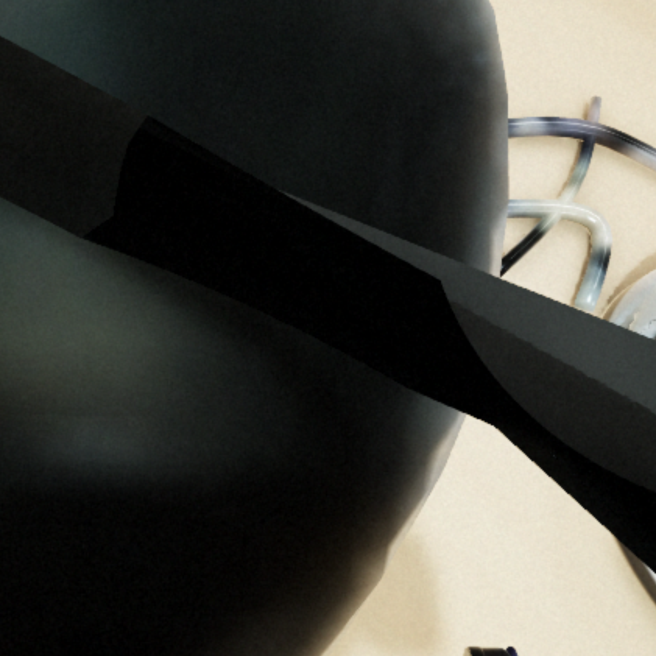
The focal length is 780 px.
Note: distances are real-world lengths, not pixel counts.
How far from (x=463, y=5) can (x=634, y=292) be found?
203 millimetres

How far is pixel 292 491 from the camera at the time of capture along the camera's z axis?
11.0cm

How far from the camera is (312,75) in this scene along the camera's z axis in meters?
0.122

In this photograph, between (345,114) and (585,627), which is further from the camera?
(585,627)

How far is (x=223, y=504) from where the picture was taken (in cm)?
10.5

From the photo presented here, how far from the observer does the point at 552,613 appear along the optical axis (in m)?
0.279

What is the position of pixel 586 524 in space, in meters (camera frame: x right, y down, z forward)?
(0.096, 0.073, 0.297)

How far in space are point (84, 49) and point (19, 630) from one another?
8.2 cm

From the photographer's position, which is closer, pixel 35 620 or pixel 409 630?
pixel 35 620

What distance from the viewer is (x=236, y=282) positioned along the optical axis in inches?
0.76

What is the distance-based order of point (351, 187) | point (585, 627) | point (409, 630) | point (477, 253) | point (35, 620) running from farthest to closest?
point (585, 627) > point (409, 630) > point (477, 253) > point (351, 187) > point (35, 620)

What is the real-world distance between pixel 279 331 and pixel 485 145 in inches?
2.45

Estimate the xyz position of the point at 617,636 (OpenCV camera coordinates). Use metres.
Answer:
(0.103, 0.110, 0.283)

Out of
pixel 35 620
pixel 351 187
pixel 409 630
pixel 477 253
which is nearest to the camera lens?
pixel 35 620

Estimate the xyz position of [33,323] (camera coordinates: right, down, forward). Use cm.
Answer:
(-4.0, -0.1, 10.3)

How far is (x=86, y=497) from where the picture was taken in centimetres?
9.8

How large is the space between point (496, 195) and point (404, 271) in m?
0.140

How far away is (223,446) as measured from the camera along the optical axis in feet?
0.343

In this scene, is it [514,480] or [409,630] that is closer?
[409,630]

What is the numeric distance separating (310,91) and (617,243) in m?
0.271

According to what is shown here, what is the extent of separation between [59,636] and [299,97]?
0.278ft

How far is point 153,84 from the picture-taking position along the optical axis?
0.116m

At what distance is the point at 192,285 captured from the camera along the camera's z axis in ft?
0.352
